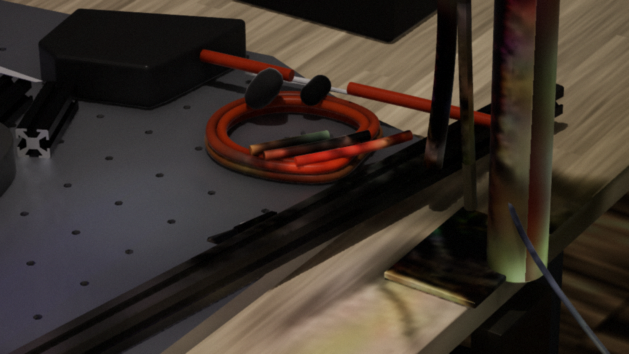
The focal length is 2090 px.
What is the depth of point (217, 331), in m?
1.14
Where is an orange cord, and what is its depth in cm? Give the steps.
Position in the image: (343, 159)
Opposite edges: (216, 161), (374, 113)
Size in the image = √((374 - 216)² + (161 - 113)²) = 165 px
Actual size ≈ 10.6 cm
Depth = focal length × actual size / size in the image = 2090 × 10.6 / 165 = 134.3 cm
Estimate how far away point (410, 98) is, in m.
1.29
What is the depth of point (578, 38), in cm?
145.1
